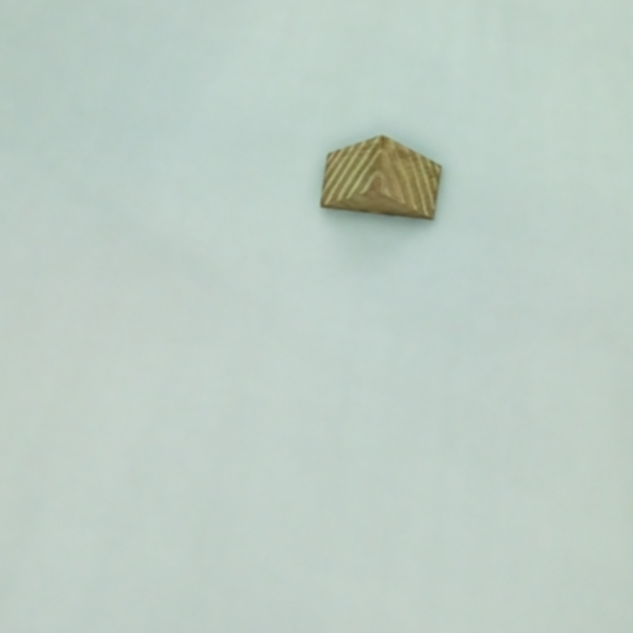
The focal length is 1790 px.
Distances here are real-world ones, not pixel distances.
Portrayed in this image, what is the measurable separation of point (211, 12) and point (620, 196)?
7.55 inches

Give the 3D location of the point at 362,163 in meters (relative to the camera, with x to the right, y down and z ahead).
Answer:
(0.018, -0.062, 0.718)

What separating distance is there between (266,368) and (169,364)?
0.039 meters

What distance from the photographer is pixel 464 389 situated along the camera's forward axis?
703mm

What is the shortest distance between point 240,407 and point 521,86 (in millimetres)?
179

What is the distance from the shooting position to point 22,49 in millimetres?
768

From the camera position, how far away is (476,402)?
701 mm

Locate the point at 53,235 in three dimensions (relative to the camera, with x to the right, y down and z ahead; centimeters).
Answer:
(-10.9, -3.3, 73.7)

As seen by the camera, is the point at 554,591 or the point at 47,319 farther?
the point at 47,319

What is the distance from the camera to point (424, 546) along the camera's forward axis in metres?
0.683

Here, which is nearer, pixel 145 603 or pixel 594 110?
pixel 145 603

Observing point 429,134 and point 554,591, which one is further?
point 429,134

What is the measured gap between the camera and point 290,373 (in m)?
0.710

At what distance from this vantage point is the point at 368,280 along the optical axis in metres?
0.721

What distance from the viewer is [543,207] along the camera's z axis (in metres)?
0.726

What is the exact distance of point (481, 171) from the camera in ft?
2.406

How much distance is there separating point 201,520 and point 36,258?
131 mm

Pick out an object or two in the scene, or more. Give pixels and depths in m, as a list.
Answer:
- wooden building block (385,190): 0.711 m
